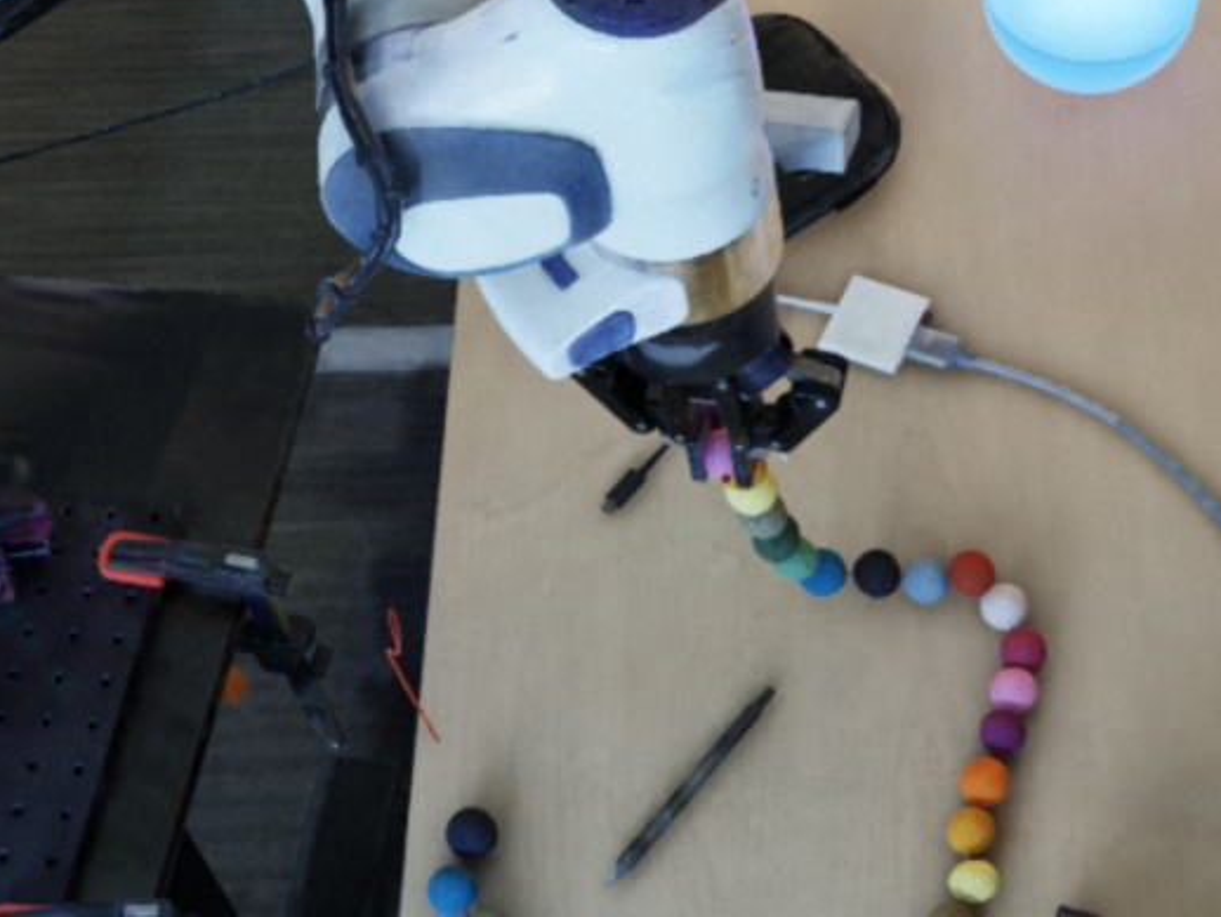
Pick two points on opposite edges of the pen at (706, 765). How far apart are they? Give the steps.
True size: about 14.3 cm
Opposite edges: (606, 886), (772, 688)
Size in the image = sqrt((772 - 606)^2 + (886 - 688)^2) = 258 px
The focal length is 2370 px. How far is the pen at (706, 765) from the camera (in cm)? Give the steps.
Depth = focal length * true size / size in the image = 2370 * 14.3 / 258 = 131.4 cm
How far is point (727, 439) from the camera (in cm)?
117.0
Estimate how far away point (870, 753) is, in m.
1.326
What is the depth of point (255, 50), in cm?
263.8
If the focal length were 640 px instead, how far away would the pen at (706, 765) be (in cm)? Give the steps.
Depth = focal length * true size / size in the image = 640 * 14.3 / 258 = 35.5 cm
